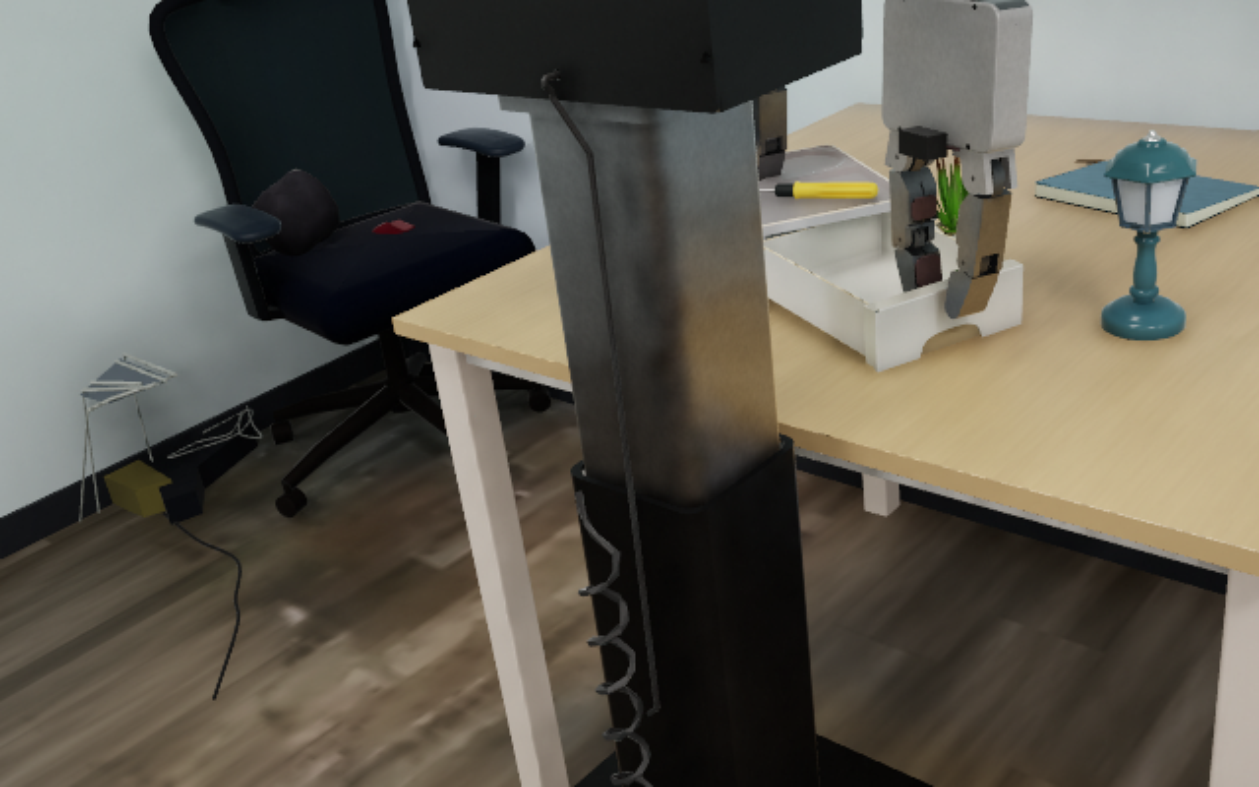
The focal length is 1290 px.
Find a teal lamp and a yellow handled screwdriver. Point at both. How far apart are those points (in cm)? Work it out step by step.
Teal lamp: pixel (1153, 160), depth ≈ 115.8 cm
Yellow handled screwdriver: pixel (797, 191), depth ≈ 147.3 cm
Offset across the image ≈ 28.0 cm
Depth offset = 147.3 − 115.8 = 31.5 cm
Distance = √(offset across the image² + depth offset²) = √(28.0² + 31.5²) = 42.1 cm
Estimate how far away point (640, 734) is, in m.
1.153
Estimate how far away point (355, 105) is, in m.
2.878
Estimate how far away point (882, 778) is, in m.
1.435
